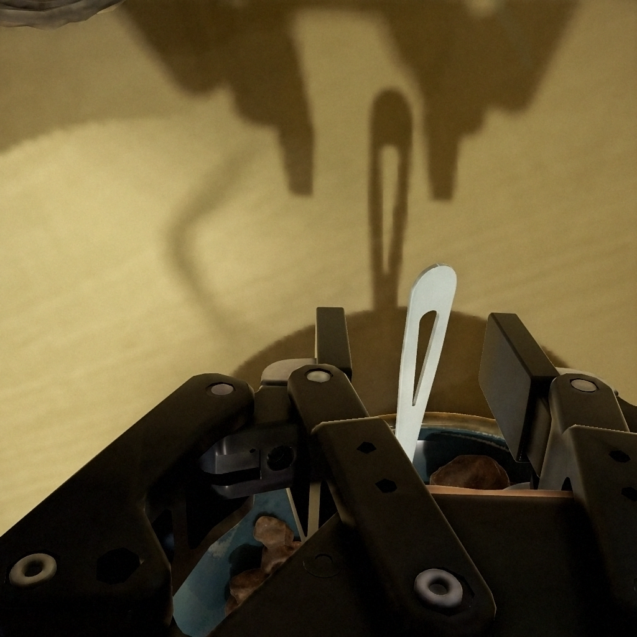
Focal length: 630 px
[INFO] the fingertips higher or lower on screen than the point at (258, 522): higher
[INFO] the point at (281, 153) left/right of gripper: left
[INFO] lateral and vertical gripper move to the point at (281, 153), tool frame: left by 3.7 cm; up by 4.1 cm
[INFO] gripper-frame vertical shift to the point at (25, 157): up by 4.0 cm
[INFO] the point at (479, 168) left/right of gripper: right
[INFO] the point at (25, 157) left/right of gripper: left
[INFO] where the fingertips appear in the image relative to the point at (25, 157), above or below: below
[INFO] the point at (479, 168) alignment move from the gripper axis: right by 2.7 cm; up by 3.7 cm
